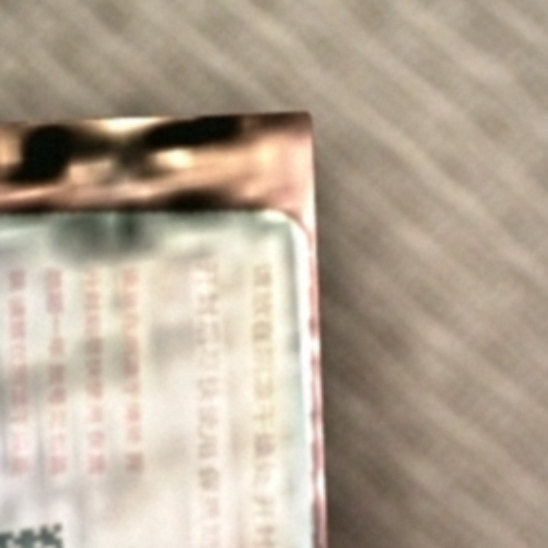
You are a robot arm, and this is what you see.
| depth reading for the point at x=210, y=499 | 15.5 centimeters |
| the point at x=210, y=499 → the point at x=284, y=305 length | 2.4 centimeters |
| depth reading for the point at x=217, y=168 | 15.8 centimeters |
| the point at x=223, y=366 camera depth | 15.7 centimeters |
| direct distance the point at x=42, y=469–the point at x=233, y=240 | 3.4 centimeters |
| depth at the point at x=42, y=469 | 15.4 centimeters |
| the point at x=187, y=381 camera distance | 15.6 centimeters |
